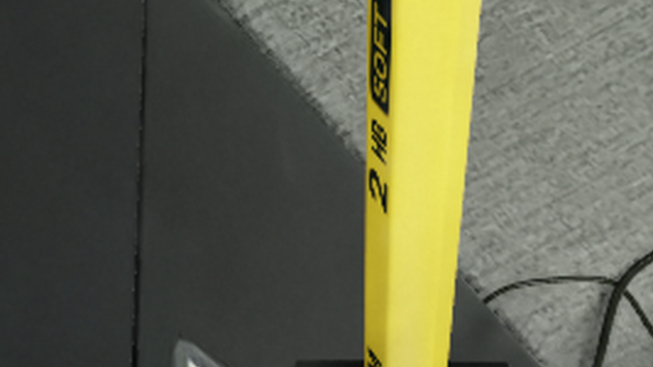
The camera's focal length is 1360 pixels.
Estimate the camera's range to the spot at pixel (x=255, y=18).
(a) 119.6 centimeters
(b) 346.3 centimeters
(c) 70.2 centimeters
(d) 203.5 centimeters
(a) 119.6 centimeters
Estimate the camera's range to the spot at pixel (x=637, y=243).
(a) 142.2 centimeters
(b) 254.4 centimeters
(a) 142.2 centimeters
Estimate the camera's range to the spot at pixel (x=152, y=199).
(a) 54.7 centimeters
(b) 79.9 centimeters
(b) 79.9 centimeters
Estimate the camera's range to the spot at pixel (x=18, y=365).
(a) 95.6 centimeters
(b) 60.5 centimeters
(b) 60.5 centimeters
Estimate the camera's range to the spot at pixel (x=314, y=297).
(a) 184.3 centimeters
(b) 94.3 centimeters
(b) 94.3 centimeters
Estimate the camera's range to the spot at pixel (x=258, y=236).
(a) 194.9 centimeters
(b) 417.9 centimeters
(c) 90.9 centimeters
(c) 90.9 centimeters
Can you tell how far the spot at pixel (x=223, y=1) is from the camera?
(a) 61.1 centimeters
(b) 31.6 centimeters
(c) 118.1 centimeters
(c) 118.1 centimeters
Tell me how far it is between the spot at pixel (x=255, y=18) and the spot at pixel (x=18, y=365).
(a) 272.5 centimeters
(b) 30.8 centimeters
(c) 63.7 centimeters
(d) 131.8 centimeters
(c) 63.7 centimeters
